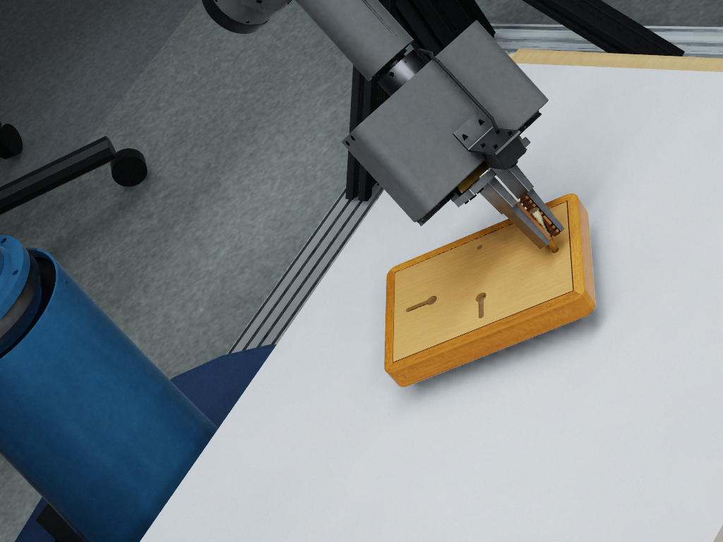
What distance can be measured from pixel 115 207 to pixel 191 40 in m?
0.380

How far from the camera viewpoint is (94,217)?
326.9 cm

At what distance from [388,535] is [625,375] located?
211mm

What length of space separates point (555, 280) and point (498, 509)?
0.186 m

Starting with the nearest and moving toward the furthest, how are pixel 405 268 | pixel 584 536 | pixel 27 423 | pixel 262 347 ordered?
pixel 584 536 < pixel 405 268 < pixel 27 423 < pixel 262 347

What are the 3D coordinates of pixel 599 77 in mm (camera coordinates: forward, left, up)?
(1791, -204, 166)

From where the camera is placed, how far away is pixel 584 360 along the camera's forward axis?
156.3 centimetres

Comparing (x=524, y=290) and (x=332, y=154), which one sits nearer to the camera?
(x=524, y=290)

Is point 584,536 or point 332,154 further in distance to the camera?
point 332,154

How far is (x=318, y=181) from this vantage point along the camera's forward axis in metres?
3.009

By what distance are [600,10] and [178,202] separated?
0.779m

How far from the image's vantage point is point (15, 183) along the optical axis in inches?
127.23

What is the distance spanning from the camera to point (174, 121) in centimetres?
333.9

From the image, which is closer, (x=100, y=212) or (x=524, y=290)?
(x=524, y=290)

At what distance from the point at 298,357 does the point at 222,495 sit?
0.142m

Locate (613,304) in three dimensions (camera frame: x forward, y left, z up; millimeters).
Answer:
(1589, -191, -25)

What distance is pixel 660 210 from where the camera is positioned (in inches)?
64.28

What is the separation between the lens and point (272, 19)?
3.393m

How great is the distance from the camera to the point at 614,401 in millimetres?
1517

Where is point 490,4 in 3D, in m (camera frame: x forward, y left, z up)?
(3.082, -0.190, 0.393)

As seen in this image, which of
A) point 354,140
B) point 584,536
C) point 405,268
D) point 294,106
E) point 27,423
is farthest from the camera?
point 294,106

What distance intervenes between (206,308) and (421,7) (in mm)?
517

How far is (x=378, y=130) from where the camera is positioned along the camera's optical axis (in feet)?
5.068
